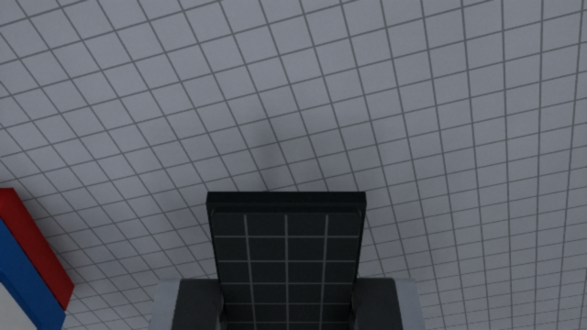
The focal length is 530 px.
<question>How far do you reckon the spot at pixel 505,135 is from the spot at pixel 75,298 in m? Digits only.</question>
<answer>0.149</answer>
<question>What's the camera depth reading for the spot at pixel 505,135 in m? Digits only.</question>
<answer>0.133</answer>
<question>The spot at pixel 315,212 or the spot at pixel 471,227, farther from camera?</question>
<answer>spot at pixel 471,227</answer>
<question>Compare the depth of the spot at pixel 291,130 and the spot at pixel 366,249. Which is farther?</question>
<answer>spot at pixel 366,249</answer>
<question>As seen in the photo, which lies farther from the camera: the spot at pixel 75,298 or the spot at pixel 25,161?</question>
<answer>spot at pixel 75,298</answer>
